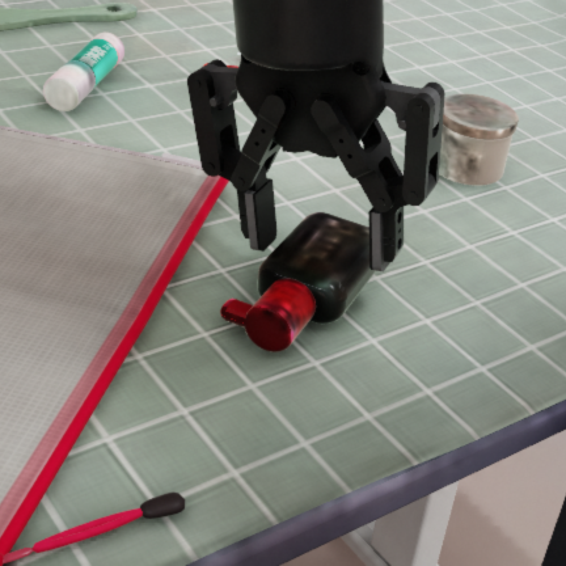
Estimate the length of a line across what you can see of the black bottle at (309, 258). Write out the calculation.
Physical span ≈ 5.3 cm
Edges: (284, 239), (357, 294)
Span in pixels = √((357 − 284)² + (294 − 239)²) = 91 px
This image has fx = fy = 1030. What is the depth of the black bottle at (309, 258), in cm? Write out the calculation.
Distance = focal length × physical span / span in pixels = 1030 × 5.3 / 91 = 60.0 cm
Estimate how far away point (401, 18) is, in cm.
98.3
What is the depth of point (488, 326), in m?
0.595
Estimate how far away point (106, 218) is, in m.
0.626
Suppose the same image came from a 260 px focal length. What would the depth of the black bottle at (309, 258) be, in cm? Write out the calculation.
Distance = focal length × physical span / span in pixels = 260 × 5.3 / 91 = 15.1 cm
